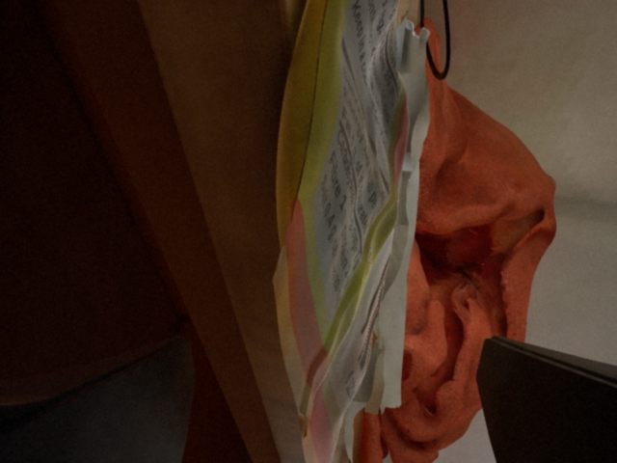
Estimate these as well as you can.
What's the camera depth reading for the snack packet at (351, 115)? Report lengths in inches.

Looks like 4.3 inches.

If you stretched a string from the snack packet at (351, 115) straight to point (453, 7), how long would it be? Report lengths in inches.

Roughly 26.6 inches.

What's the depth to point (553, 354)? Report lengths in inches.

Depth: 4.0 inches.

Does point (523, 461) appear deeper in the image than point (67, 150)? (yes/no)

no

what is distance of point (453, 7) to the camera
Report lengths in inches.

I'd estimate 28.9 inches.

Check: point (478, 43) nearer than 40 inches to camera? (yes/no)

yes

